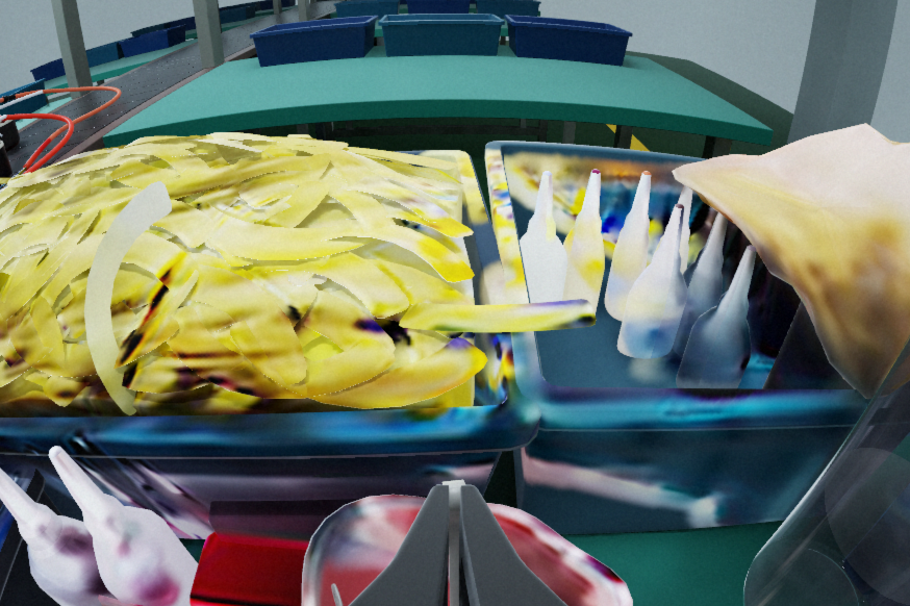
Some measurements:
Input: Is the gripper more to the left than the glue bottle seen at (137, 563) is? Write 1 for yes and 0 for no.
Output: 0
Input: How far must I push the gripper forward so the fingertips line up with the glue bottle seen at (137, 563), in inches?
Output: About 0.7 in.
